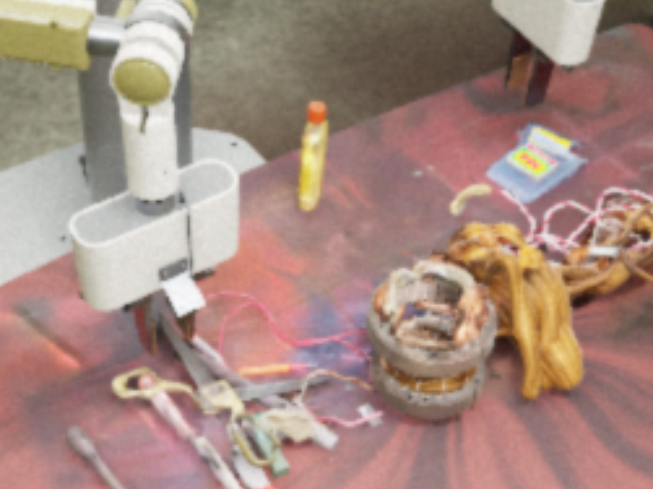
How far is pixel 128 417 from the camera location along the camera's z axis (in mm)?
1333

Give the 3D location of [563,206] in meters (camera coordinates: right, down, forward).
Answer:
(0.287, -0.045, 1.610)

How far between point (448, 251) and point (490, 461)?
9.56 inches

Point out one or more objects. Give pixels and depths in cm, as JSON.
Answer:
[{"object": "dark rod", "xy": [89, 453], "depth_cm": 127.6}, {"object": "motor stator", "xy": [448, 355], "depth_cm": 127.8}, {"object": "scissors", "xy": [212, 404], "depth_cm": 132.0}]

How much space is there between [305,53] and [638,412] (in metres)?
1.785

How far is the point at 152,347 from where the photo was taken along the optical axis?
116.6cm

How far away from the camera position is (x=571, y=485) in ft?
4.309

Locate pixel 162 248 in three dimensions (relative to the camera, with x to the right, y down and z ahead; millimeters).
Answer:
(-139, 3, 1073)

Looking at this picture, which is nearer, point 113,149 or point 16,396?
point 16,396

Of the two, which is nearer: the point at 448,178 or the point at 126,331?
the point at 126,331

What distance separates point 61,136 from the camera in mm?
2756

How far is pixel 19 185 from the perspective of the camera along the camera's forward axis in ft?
6.916

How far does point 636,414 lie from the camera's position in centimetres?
138.4

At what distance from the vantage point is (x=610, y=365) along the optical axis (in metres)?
1.431

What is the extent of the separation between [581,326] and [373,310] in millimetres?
284

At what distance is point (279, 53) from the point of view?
9.877 ft

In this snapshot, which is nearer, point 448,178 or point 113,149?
point 448,178

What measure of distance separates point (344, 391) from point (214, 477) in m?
0.180
